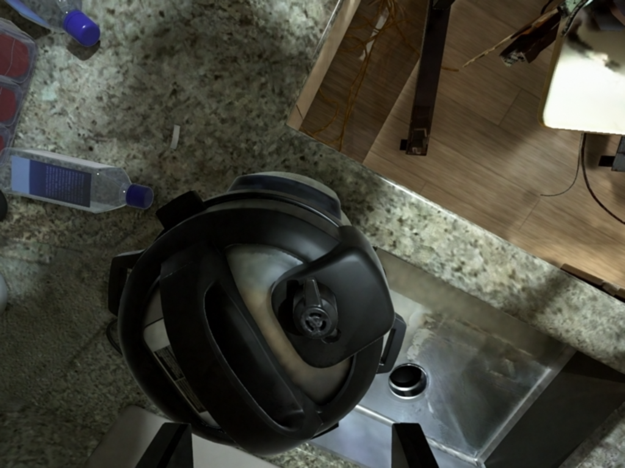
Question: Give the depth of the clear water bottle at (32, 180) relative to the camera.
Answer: That's 16 inches.

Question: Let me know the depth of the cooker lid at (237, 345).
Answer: I'd say 9 inches.

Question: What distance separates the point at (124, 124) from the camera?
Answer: Depth: 17 inches.

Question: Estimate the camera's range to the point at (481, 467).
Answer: Around 29 inches.

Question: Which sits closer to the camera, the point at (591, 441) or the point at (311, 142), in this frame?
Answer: It's the point at (311, 142).

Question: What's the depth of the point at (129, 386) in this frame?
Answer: Close to 21 inches.

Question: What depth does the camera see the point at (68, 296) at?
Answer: I'd estimate 20 inches.

